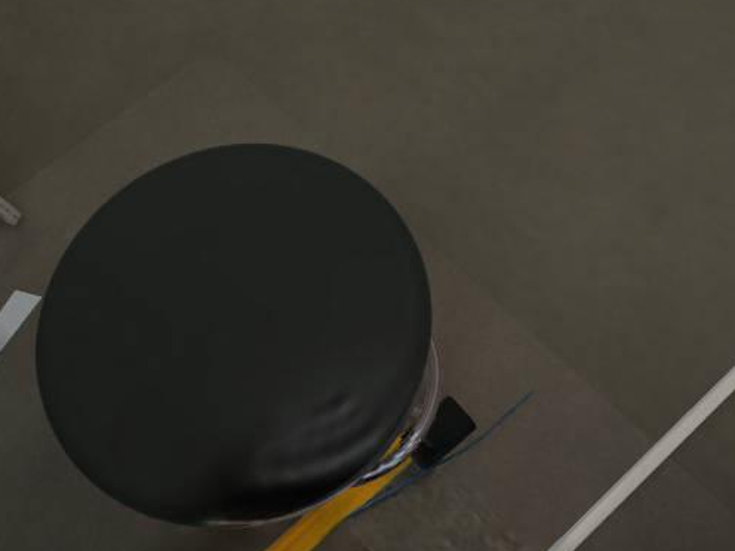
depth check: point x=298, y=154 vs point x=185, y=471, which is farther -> point x=298, y=154
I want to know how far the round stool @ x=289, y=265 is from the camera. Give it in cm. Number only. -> 45.0
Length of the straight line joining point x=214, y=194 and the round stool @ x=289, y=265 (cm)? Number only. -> 9.4
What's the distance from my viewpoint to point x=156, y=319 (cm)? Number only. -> 44.0
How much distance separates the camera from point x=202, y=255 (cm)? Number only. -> 45.9
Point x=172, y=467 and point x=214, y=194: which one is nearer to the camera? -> point x=172, y=467
